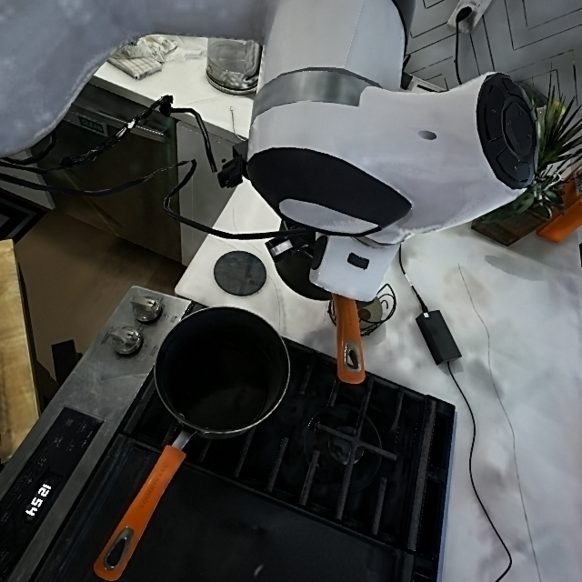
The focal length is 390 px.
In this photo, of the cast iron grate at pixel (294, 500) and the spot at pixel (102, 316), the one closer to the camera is the cast iron grate at pixel (294, 500).
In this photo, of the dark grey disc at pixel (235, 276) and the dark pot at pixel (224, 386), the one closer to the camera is the dark pot.
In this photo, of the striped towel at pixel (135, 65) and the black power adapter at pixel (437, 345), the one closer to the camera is the black power adapter.
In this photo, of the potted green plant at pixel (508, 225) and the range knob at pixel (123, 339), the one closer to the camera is the range knob.
